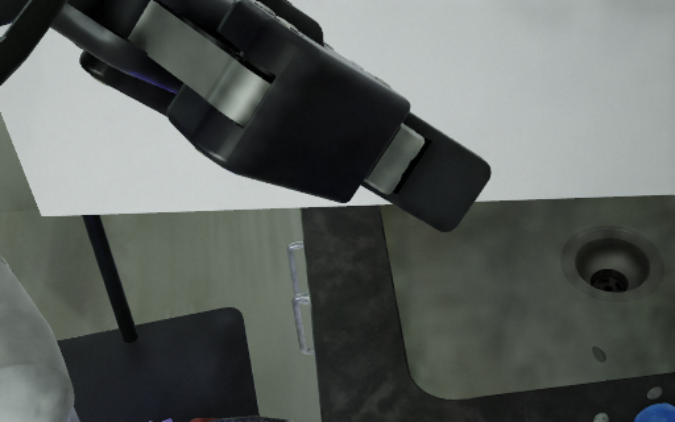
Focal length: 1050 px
Of the two, the spot at pixel (551,139) and the spot at pixel (393,319), which one is farther back? The spot at pixel (393,319)
For the spot at pixel (647,409) and the spot at pixel (149,414), whose distance to the camera is larger? The spot at pixel (149,414)
depth of the spot at pixel (460,420) Roughly 36.9 in
Please report the distance between the lens and the spot at pixel (310,273). Roughly 42.3 in
Distance of the spot at pixel (563,302) from the lens? Roughly 47.7 in
